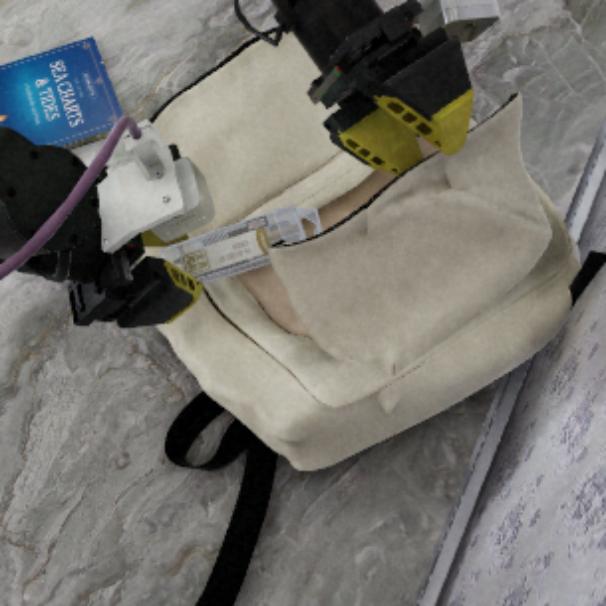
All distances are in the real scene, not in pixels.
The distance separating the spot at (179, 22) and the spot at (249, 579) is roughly 23.4 inches.
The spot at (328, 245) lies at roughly 19.7 inches from the camera.
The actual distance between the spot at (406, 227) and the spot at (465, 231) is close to 2.1 inches.
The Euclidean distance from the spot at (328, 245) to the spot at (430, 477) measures 8.3 inches.
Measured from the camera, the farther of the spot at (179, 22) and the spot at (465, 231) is the spot at (179, 22).
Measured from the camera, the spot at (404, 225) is 20.6 inches away.
